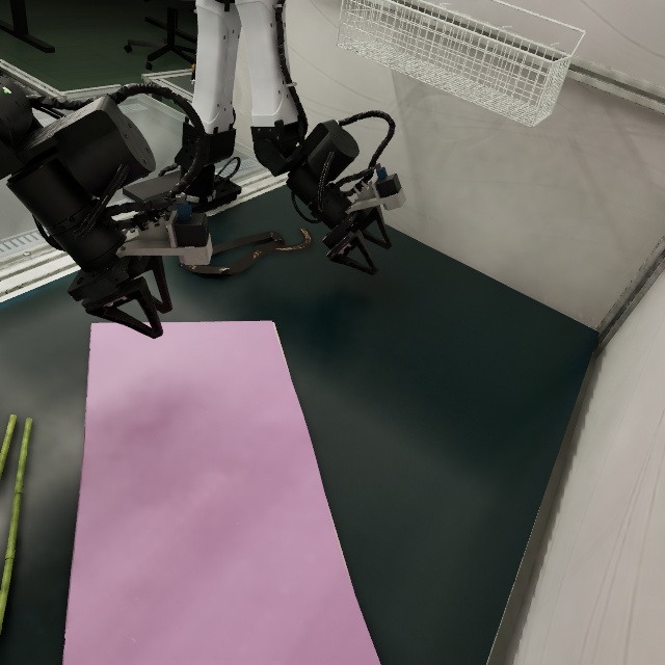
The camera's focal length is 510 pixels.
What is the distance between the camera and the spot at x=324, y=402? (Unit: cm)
68.6 centimetres
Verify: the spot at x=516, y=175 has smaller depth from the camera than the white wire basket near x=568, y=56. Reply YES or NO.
NO
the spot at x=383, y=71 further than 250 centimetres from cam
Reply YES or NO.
NO
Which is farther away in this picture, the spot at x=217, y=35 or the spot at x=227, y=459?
the spot at x=217, y=35
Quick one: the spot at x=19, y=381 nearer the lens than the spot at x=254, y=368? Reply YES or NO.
YES
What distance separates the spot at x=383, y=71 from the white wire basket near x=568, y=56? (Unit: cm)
36.1 centimetres
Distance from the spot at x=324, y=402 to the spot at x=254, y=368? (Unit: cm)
10.7 centimetres
